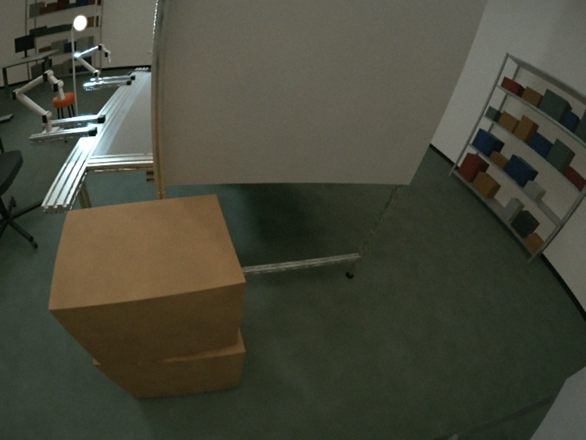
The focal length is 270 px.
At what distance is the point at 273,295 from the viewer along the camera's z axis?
54.79 inches

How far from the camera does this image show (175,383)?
77.0cm

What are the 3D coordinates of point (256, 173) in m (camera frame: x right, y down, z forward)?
(-0.116, -0.151, 0.861)

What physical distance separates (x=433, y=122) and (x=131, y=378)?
1.42m

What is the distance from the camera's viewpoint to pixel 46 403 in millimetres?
622

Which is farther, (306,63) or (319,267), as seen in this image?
(319,267)

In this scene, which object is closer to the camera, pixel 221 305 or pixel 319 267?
pixel 221 305

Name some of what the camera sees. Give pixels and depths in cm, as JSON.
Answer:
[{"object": "cardboard boxes", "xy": [118, 299], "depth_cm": 40.5}]

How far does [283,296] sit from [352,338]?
42.1cm

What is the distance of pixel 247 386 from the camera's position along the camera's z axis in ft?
3.28

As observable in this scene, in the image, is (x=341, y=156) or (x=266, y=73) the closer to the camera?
(x=266, y=73)

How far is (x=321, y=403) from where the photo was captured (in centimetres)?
100.0

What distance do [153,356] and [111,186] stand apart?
63.69 inches

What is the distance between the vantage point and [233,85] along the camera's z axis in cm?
64.1

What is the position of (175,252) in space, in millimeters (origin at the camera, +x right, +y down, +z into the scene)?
(-240, 66, 517)

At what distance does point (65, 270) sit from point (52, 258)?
1.21m

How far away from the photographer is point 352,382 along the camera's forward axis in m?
1.10

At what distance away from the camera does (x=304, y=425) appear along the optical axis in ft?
3.00
